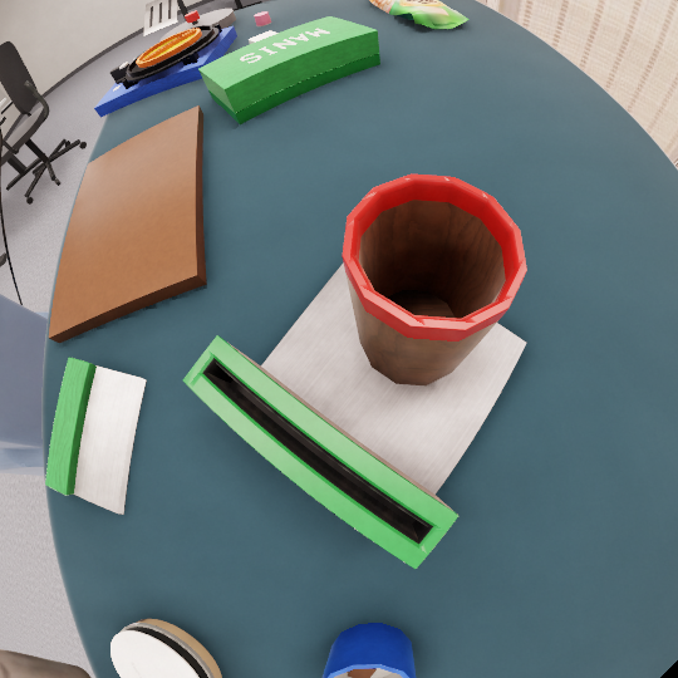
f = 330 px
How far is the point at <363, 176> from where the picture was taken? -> About 225 mm from the camera.
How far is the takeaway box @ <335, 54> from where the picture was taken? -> About 248 mm from the camera.
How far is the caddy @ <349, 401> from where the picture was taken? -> About 171 mm from the camera.
